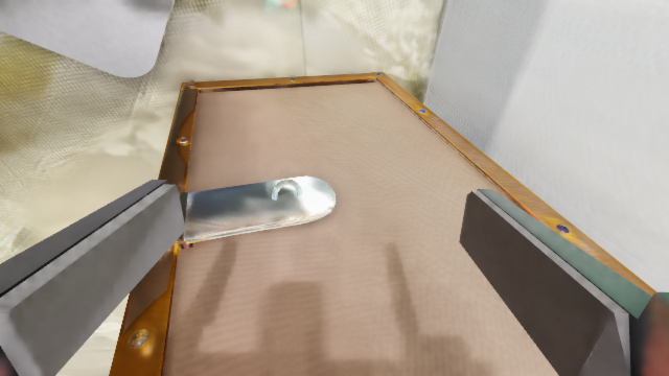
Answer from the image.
Input: Which is the more faraway one, the spot at (164,188) or the spot at (297,109)?
Output: the spot at (297,109)
Input: What depth does the camera see the spot at (223,251) at, in cm?
Output: about 14.6 centimetres
Input: depth from camera for the spot at (457,206)
[cm]
Output: about 18.2 centimetres
Input: What is the Euclidean distance between the spot at (338,236) and the spot at (399,374), in cm?
Output: about 7.1 centimetres
